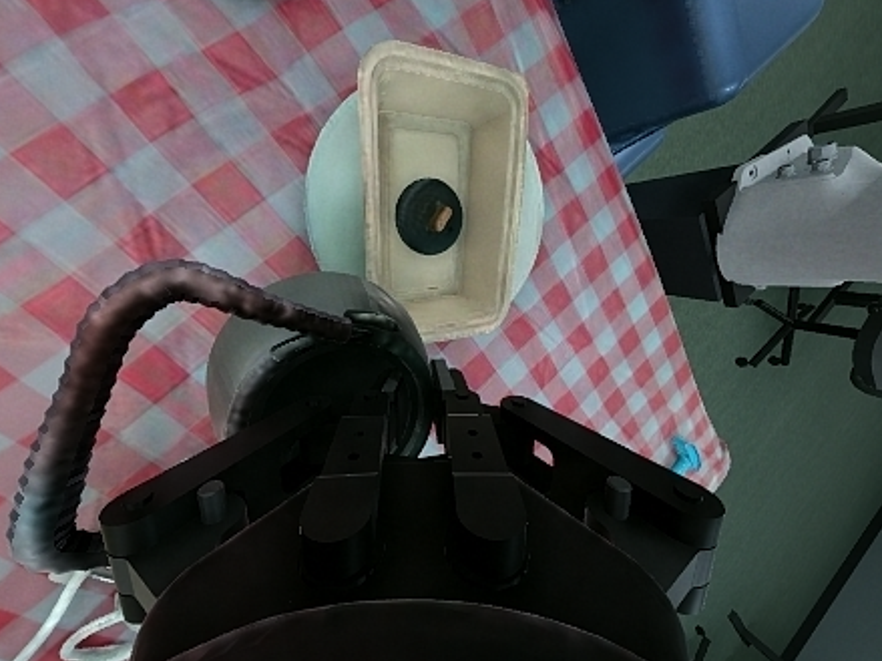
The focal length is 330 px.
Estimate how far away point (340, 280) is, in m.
0.146
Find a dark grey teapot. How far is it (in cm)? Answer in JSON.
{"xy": [334, 344], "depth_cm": 11.6}
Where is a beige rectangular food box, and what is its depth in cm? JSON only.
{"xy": [487, 131], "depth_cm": 25.6}
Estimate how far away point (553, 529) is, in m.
0.063
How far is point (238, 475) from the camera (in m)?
0.081
